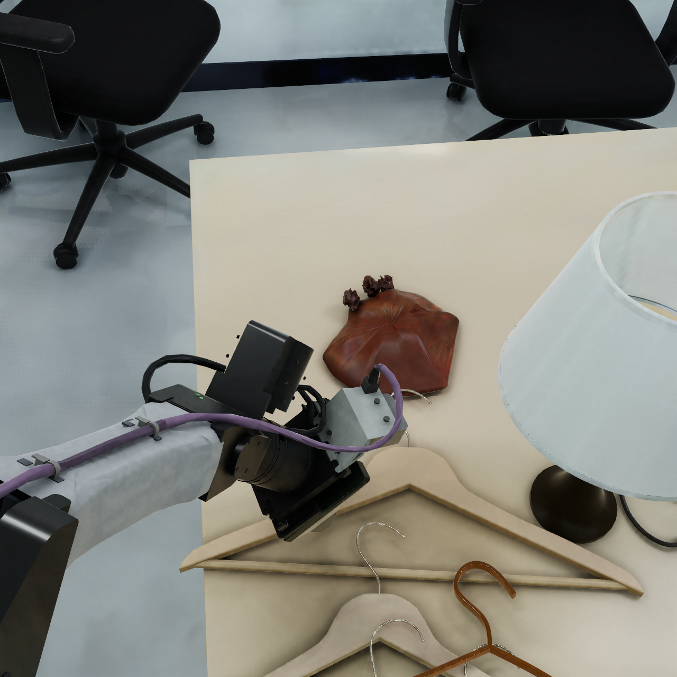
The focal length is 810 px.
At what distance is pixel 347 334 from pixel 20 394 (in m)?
1.14

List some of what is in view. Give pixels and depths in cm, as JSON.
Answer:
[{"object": "brown leather pouch", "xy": [371, 332], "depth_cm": 96.7}, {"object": "brown hanger", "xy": [464, 657], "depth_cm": 72.5}, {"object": "pale wooden hanger", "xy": [434, 478], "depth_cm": 86.3}, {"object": "swivel chair", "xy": [49, 81], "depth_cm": 180.8}]

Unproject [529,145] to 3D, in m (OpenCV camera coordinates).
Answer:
(0.295, -0.297, 1.256)

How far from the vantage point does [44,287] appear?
2042 millimetres

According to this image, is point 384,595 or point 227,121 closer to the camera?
point 384,595

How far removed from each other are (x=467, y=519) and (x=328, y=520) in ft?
0.51

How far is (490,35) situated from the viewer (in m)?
2.07

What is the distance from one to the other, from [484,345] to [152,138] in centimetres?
154.3

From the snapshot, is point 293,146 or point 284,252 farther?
point 293,146

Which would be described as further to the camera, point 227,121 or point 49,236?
point 227,121

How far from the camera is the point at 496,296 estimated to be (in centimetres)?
105.3

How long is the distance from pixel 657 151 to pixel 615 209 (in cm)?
72.4

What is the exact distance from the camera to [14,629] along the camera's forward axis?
375 millimetres

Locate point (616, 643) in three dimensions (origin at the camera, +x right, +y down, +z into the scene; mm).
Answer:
(264, 290, 772)

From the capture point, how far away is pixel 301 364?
2.212 ft

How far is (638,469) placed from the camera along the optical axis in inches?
25.02

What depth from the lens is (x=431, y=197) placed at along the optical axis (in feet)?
3.85

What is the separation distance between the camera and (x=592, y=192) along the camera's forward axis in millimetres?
1189
